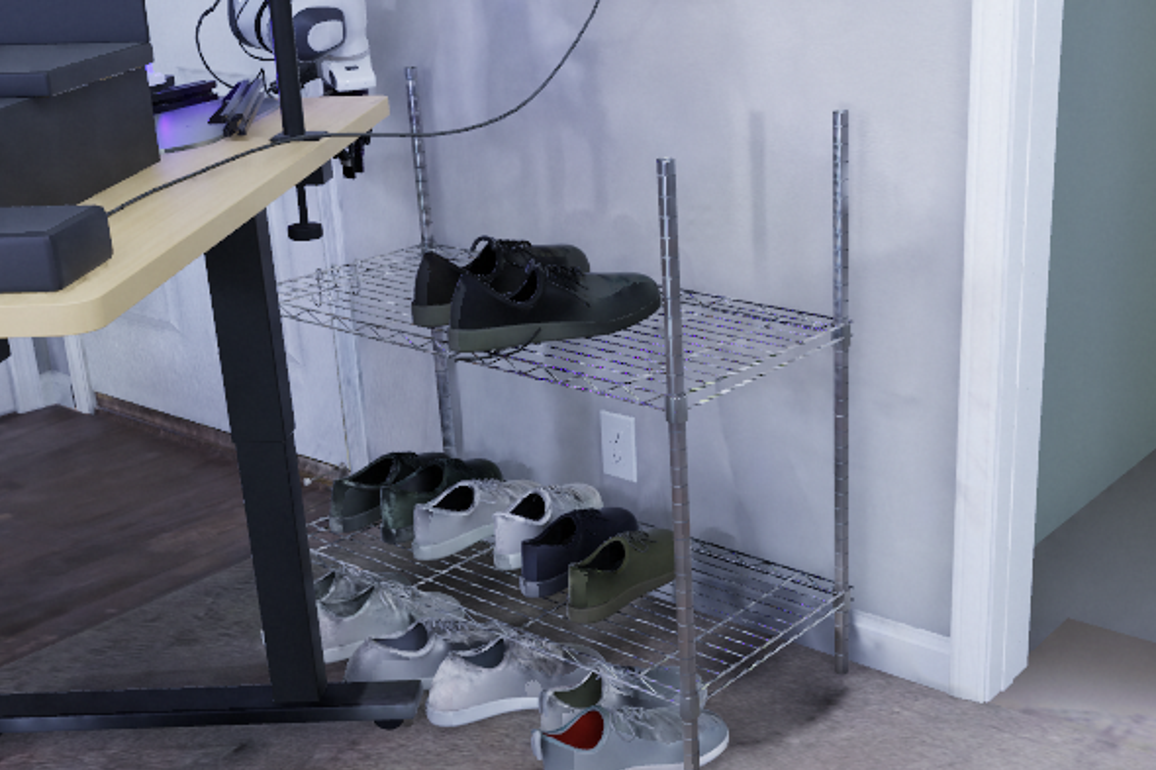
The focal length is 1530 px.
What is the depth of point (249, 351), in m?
2.08
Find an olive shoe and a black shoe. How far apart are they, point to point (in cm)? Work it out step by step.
Olive shoe: pixel (602, 580), depth: about 227.2 cm
Black shoe: pixel (494, 318), depth: about 210.9 cm
Offset across the image: about 40.2 cm
Depth offset = 227.2 - 210.9 = 16.3 cm
Distance = sqrt(offset across the image^2 + depth offset^2) = sqrt(40.2^2 + 16.3^2) = 43.4 cm
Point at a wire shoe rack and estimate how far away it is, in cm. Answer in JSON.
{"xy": [841, 622], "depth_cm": 239.2}
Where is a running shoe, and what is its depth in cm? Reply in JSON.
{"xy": [584, 759], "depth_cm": 209.5}
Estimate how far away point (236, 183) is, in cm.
149.4
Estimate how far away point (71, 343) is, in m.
3.60
